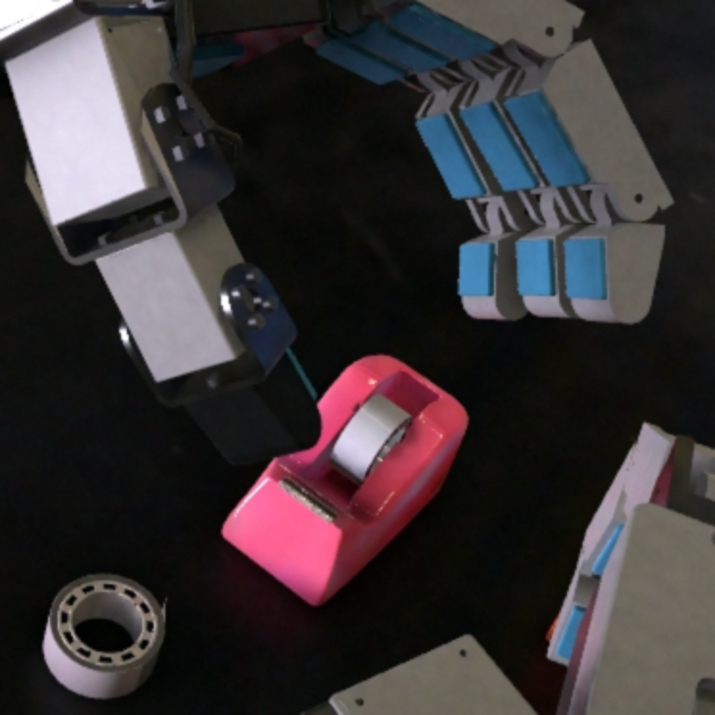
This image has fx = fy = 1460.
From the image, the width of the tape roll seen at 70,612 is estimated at 40 millimetres.
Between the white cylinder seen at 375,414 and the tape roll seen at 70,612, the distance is 142 millimetres.
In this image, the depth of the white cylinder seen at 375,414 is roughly 577 millimetres.
